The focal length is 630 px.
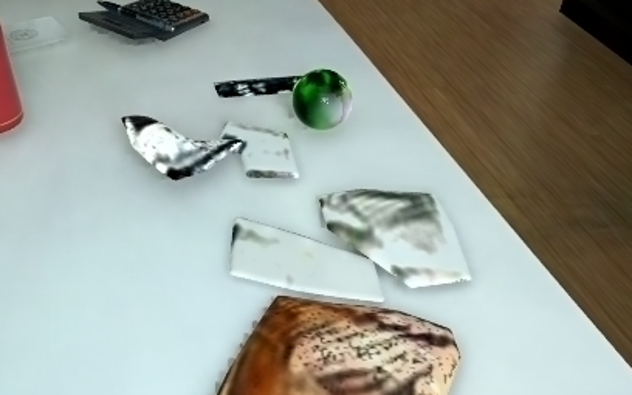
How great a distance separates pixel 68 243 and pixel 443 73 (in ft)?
7.020

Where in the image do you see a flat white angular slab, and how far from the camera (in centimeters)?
[415, 254], 52.4 centimeters

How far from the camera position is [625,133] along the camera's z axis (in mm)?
2209

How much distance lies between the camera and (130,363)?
0.430 meters

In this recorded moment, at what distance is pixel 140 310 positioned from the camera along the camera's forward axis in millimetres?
470

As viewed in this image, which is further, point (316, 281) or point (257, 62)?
point (257, 62)

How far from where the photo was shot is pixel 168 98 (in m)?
0.725

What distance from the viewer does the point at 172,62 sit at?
79.6cm

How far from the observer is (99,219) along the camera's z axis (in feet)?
1.806

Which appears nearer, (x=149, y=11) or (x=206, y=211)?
(x=206, y=211)

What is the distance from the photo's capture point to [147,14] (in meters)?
0.830

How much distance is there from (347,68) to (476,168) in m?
1.259

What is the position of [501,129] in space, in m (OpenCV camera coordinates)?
(0.619, -0.224, 2.180)

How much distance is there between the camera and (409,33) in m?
2.763

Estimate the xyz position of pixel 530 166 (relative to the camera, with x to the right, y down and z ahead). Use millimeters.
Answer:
(665, -92, 2012)

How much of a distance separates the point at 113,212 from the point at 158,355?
17.0 cm

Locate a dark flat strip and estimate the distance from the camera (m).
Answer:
(279, 84), 0.762 m

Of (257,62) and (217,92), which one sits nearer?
(217,92)

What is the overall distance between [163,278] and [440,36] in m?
2.461
